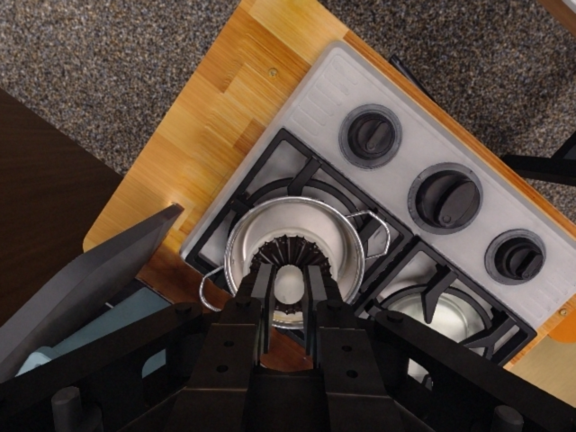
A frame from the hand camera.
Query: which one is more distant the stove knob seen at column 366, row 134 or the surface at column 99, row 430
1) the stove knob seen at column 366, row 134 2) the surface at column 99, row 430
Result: 1)
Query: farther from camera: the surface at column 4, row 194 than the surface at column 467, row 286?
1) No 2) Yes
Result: 2)
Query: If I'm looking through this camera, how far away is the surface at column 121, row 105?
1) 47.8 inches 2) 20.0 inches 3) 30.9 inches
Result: 3)
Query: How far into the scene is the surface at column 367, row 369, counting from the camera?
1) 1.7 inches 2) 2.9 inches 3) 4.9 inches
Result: 2)
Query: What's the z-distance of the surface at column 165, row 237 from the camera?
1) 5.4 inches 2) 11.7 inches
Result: 2)
